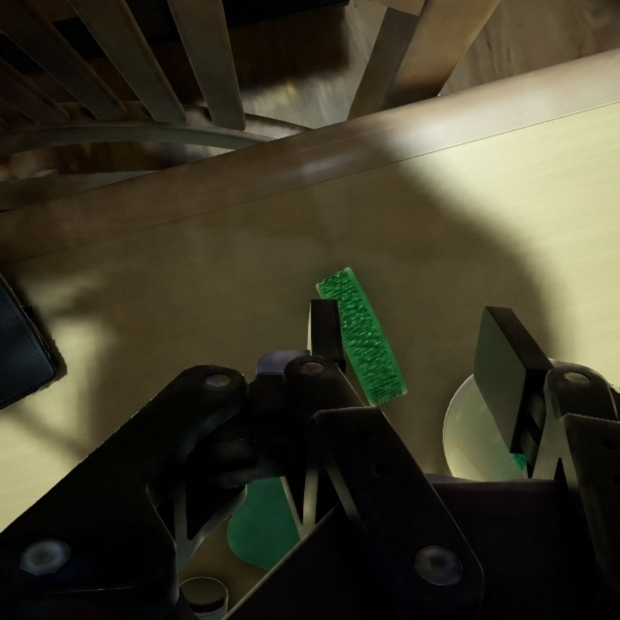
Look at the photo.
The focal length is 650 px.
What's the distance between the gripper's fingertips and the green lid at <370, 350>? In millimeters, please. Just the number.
80
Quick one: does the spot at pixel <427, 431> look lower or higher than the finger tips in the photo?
lower
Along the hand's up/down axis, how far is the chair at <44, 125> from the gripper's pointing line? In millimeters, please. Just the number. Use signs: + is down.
-9
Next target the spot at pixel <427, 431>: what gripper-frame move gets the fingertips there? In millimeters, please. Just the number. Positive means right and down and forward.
35, 109, 115
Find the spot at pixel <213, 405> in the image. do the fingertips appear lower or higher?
higher
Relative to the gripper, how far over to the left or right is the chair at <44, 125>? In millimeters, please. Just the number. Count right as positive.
-222
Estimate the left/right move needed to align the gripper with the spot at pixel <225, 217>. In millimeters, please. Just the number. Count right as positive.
-63
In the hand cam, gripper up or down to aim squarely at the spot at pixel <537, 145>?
up
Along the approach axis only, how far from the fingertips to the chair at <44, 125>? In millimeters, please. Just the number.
352
